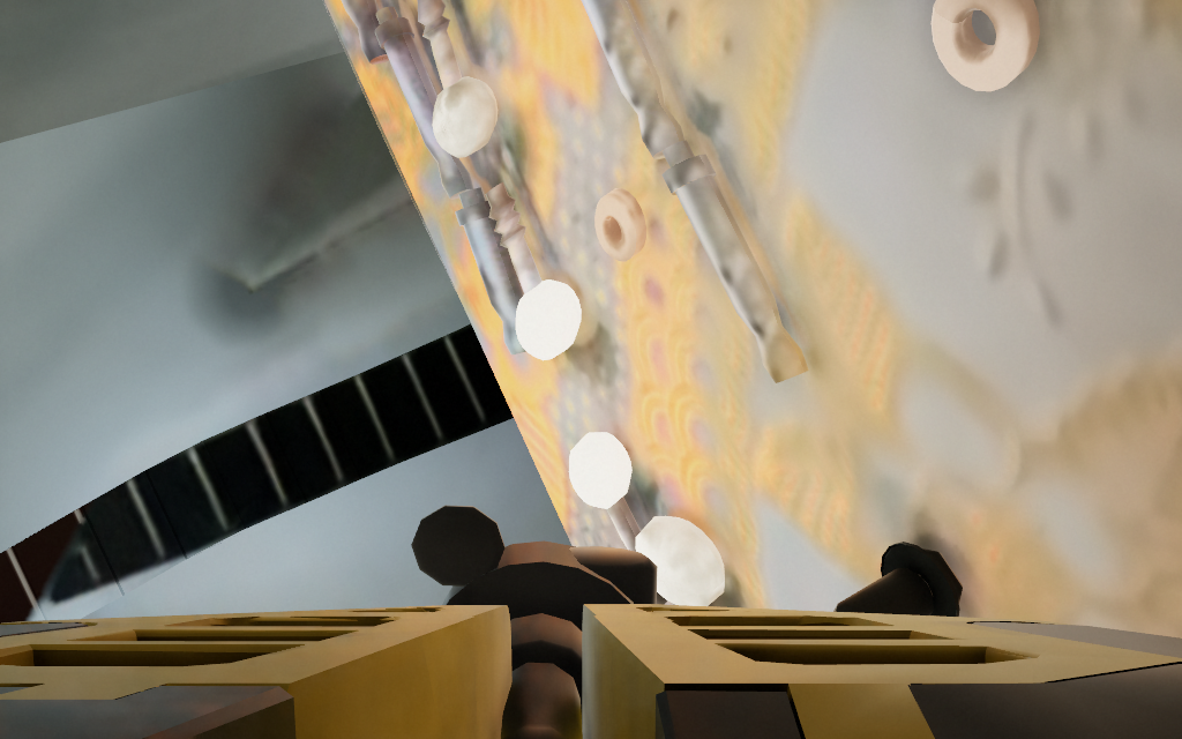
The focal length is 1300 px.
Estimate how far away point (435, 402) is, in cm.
64.1
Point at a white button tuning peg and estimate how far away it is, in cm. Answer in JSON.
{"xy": [541, 319], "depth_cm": 23.6}
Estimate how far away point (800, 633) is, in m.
0.06
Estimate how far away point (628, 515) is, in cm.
24.7
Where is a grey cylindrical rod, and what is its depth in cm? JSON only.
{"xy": [417, 92], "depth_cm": 25.4}
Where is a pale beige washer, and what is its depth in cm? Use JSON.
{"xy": [956, 22], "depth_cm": 13.9}
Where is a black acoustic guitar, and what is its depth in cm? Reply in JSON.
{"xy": [187, 486], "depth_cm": 61.5}
